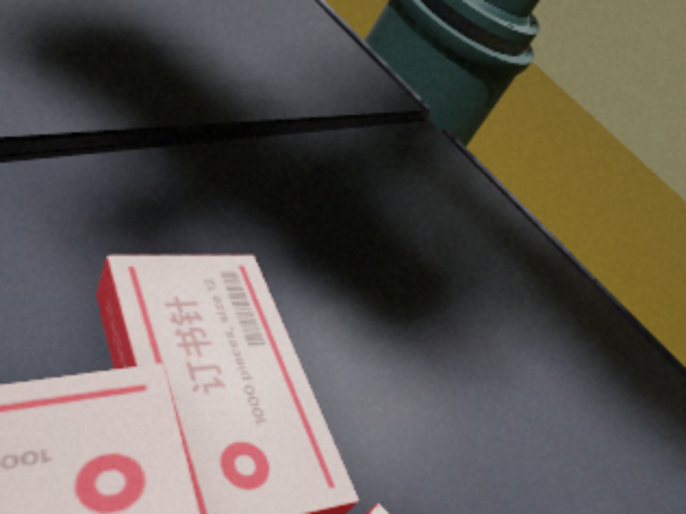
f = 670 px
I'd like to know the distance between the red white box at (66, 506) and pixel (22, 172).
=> approximately 11.0cm
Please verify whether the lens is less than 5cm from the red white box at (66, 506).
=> no
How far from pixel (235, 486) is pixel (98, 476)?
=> approximately 3.3cm
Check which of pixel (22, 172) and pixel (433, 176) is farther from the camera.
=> pixel (433, 176)
